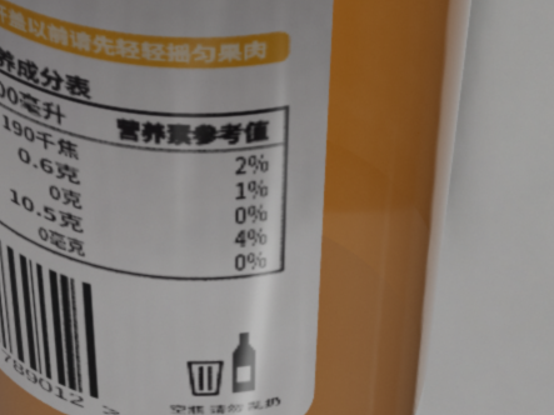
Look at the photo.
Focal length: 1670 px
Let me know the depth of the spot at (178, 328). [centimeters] It's about 15.7 cm away.
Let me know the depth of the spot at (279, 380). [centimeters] It's about 16.4 cm away.
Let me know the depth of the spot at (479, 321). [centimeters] It's about 22.8 cm away.
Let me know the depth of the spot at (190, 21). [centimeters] It's about 13.4 cm away.
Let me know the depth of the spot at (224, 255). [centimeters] It's about 15.1 cm away.
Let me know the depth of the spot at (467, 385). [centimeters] It's about 23.6 cm away.
